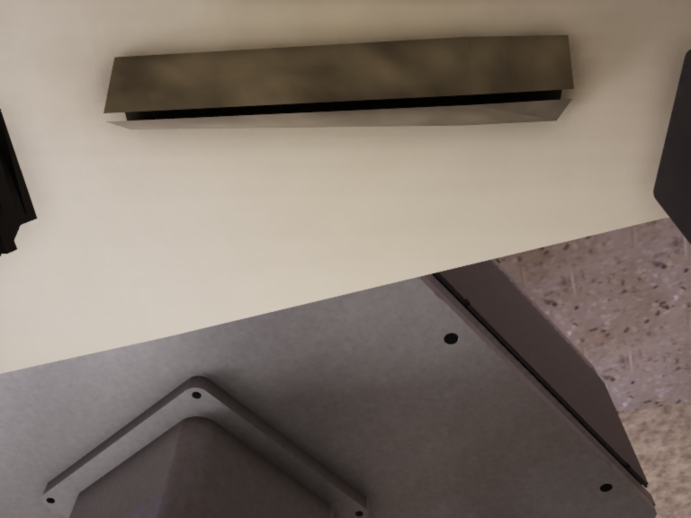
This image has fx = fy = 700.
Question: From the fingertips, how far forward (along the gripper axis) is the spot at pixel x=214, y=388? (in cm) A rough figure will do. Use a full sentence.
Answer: The gripper's remaining advance to be level with the spot at pixel x=214, y=388 is 27 cm.

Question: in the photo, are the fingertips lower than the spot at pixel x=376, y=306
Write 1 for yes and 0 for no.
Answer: 0.

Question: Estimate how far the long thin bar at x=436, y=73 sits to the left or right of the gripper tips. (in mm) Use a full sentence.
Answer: Measured sideways from the fingers, the position of the long thin bar at x=436, y=73 is 13 mm to the right.

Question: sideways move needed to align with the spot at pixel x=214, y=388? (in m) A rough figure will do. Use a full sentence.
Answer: The left/right gap between the gripper fingers and the spot at pixel x=214, y=388 measures 0.09 m to the left.

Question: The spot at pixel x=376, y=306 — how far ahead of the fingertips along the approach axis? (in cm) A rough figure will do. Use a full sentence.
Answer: Counting only the direction the gripper points, the spot at pixel x=376, y=306 is ahead of the jaw tips by 28 cm.

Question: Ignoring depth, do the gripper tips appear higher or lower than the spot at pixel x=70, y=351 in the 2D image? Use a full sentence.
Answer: The gripper tips are higher in the 2D image.

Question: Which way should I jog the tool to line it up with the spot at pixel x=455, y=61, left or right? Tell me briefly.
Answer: The spot at pixel x=455, y=61 lies to the gripper's right.

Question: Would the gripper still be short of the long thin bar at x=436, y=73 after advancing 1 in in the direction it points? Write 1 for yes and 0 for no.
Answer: 0

